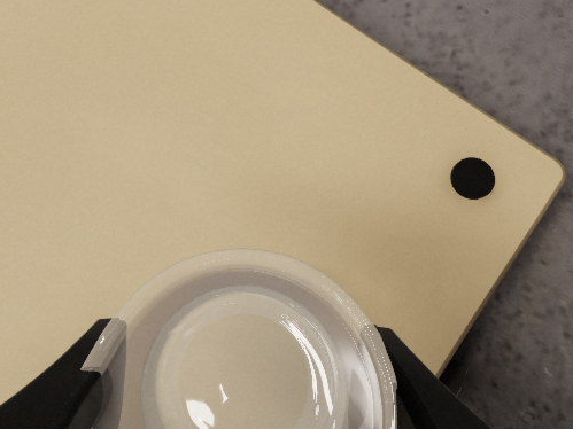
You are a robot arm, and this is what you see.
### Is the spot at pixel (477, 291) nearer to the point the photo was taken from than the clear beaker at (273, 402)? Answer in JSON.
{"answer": false}

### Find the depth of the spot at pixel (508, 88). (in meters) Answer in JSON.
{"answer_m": 0.235}

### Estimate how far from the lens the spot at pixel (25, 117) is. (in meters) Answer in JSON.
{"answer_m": 0.202}

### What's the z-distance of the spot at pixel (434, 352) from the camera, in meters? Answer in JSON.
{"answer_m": 0.198}

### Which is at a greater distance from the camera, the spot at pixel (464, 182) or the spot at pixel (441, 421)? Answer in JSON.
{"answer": "spot at pixel (464, 182)"}

